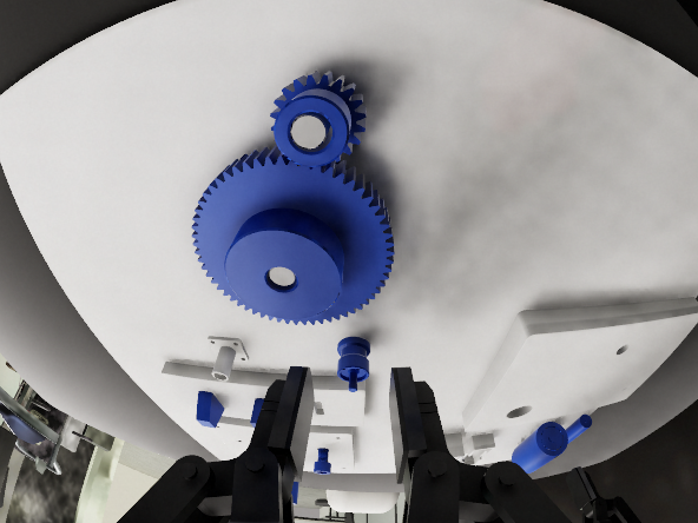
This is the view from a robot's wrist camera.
does the gripper need to shift right to line up with the blue block seen at [208, 410] No
The large blue cylinder sits on which side of the fingers, left or right? Right
What's the distance between the gripper's fingertips and the blue disc seen at [344, 266]? 1.9 inches
In the end effector's frame, what is the left/right and up/down move toward the spot at [380, 132]? Right by 0.4 inches, then up by 3.4 inches
